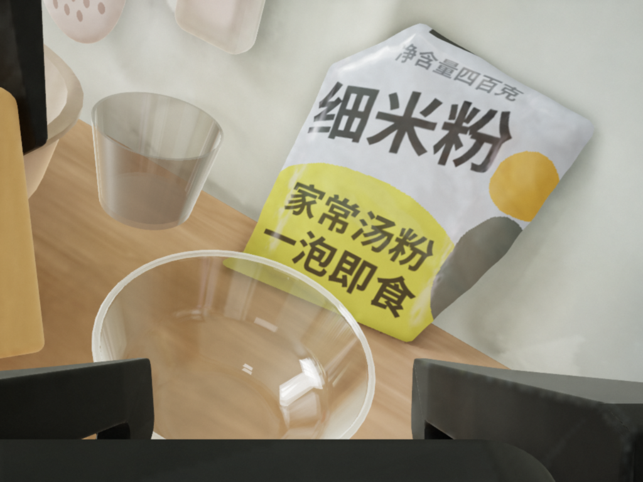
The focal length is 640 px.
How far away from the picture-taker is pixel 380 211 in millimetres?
363

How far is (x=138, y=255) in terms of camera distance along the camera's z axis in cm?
38.5

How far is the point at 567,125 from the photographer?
0.32 meters

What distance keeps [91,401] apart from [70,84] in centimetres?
28.6

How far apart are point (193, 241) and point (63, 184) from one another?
0.09 metres

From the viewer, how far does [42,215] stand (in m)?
0.39

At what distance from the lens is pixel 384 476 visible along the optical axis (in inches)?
1.53

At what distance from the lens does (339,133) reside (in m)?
0.36

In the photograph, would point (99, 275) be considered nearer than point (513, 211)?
No

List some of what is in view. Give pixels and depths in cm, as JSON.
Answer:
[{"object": "clear tumbler", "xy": [164, 144], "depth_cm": 43.8}, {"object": "noodle packet", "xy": [373, 182], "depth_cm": 36.1}]

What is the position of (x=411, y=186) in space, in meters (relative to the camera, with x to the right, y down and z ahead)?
(0.050, -0.030, 0.352)

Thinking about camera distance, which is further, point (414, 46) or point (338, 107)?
point (338, 107)

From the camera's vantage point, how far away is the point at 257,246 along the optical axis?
1.321ft

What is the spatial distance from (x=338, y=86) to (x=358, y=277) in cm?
11.2

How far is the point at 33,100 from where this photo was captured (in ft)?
0.45

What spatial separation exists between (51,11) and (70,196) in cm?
11.9

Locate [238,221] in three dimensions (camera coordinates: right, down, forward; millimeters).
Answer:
(-57, -14, 442)
